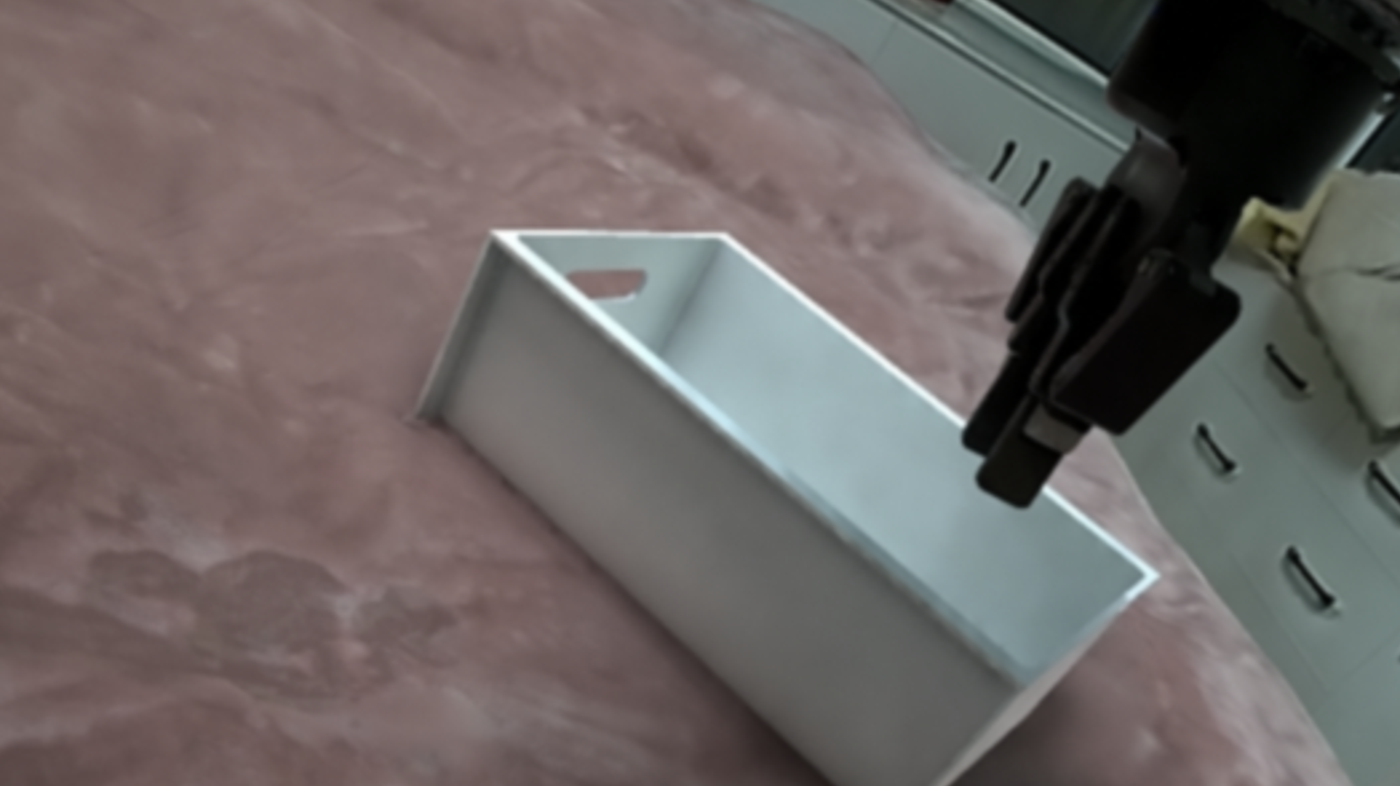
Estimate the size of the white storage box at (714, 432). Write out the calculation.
Real size: about 29.4 cm
Endpoints: (489, 233), (1030, 711)
Apparent size = sqrt((1030 - 489)^2 + (711 - 233)^2) = 722 px
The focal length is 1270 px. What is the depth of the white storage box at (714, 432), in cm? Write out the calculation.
Distance from the camera = focal length * real size / apparent size = 1270 * 29.4 / 722 = 51.7 cm
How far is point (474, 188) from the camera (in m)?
0.783
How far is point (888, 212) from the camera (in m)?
1.107
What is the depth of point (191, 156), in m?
0.641
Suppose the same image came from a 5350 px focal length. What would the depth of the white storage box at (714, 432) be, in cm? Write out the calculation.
Distance from the camera = focal length * real size / apparent size = 5350 * 29.4 / 722 = 217.9 cm
